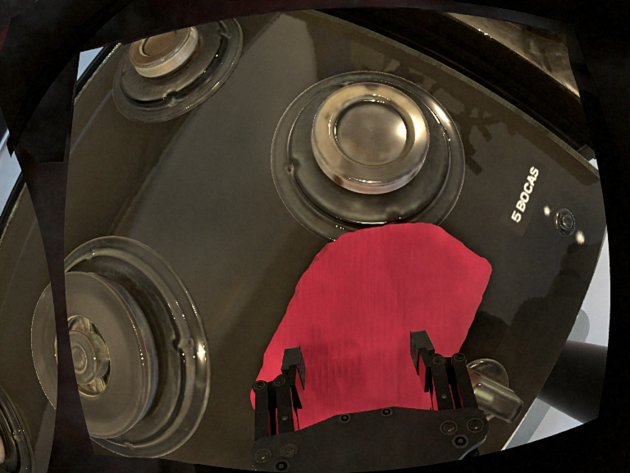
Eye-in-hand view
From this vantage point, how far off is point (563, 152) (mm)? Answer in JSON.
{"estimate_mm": 223}
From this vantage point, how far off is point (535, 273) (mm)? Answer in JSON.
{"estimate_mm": 211}
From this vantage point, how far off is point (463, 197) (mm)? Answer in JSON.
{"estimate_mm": 227}
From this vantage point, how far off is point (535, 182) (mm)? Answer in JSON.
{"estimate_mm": 222}
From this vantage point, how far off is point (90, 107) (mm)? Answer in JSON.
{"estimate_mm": 280}
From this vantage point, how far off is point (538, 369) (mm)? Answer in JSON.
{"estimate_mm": 199}
